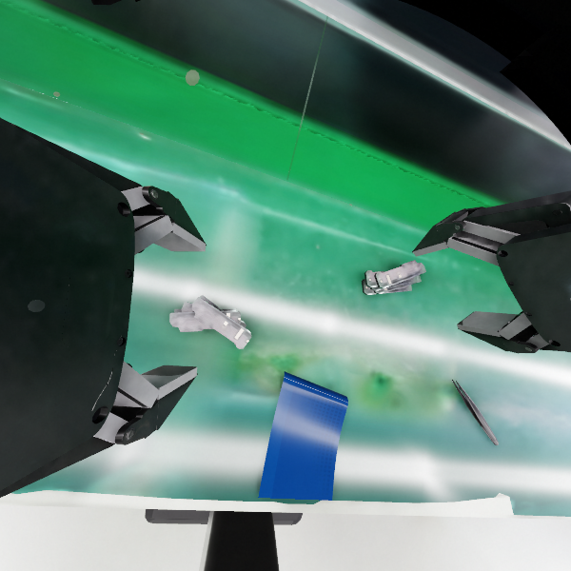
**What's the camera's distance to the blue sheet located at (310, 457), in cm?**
22.0 centimetres.

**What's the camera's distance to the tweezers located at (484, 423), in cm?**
26.2 centimetres.

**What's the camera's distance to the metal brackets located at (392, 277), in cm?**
24.3 centimetres.

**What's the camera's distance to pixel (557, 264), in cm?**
9.7 centimetres.

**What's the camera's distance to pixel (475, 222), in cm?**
13.6 centimetres.

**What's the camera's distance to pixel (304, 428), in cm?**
22.3 centimetres.

